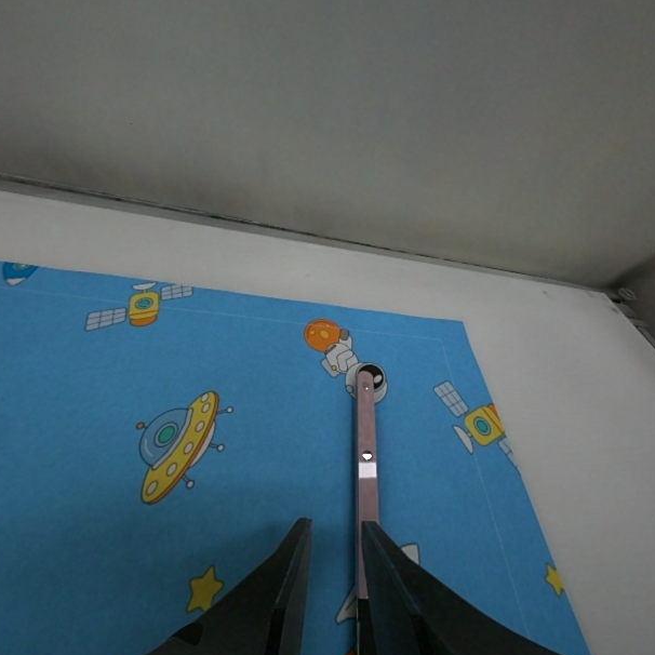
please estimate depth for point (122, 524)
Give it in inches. 4.6 in
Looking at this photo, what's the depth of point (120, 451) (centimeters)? 13.2 cm
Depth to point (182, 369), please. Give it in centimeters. 16.3 cm
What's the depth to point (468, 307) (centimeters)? 25.0 cm
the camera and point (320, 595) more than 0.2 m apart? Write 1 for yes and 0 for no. 0
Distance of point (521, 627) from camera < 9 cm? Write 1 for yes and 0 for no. 0
